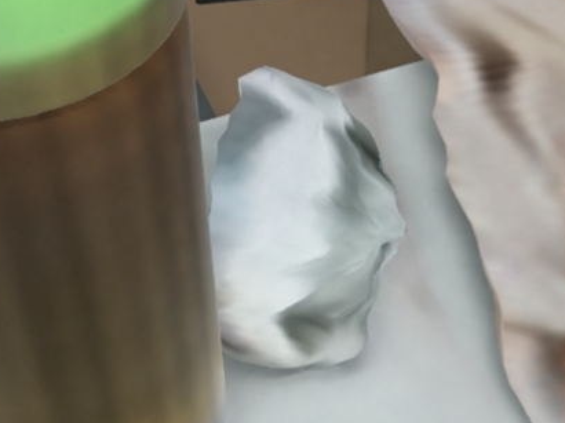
1. Estimate the distance between the camera and the surface at [51, 364].
About 26.4 centimetres
2. Estimate the distance between the camera and the surface at [194, 115].
About 25.4 centimetres
3. Estimate the distance between the camera and the surface at [70, 230].
About 23.6 centimetres
4. Estimate the distance between the camera and the surface at [228, 225].
About 35.0 centimetres
5. Estimate the distance between the camera and the surface at [283, 350].
About 34.5 centimetres
6. Estimate the distance between the camera and the surface at [47, 215].
About 23.1 centimetres
